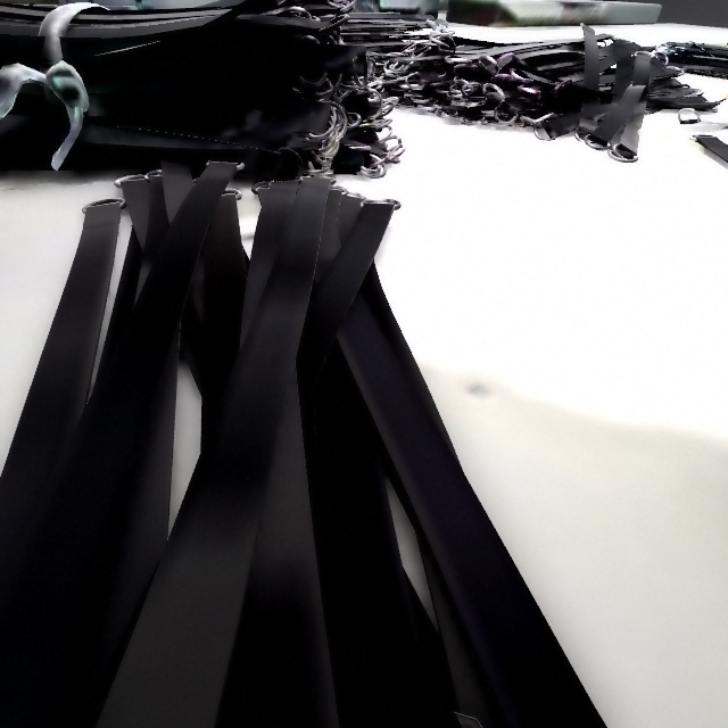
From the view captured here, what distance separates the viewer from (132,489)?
0.12m

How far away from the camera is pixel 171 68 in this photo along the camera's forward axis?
288 millimetres

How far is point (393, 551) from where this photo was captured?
106 millimetres

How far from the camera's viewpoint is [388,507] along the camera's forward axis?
115mm

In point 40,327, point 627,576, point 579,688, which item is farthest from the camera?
point 40,327

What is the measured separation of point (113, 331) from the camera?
0.568 ft

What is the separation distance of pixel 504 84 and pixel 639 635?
49.5 cm

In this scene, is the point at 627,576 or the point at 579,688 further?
the point at 627,576

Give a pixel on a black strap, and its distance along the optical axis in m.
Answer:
(198, 629), 0.078 m

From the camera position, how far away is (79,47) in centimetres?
28.1

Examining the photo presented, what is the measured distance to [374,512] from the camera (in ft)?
0.37

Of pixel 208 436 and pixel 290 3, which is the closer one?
pixel 208 436

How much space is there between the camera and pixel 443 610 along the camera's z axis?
0.10 m

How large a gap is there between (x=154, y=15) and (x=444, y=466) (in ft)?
1.20

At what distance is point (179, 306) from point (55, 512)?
86mm

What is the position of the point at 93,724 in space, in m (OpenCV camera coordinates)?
(-0.043, 0.057, 0.073)

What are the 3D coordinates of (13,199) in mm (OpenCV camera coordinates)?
(-207, -97, 272)

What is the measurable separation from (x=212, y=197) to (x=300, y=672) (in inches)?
9.23
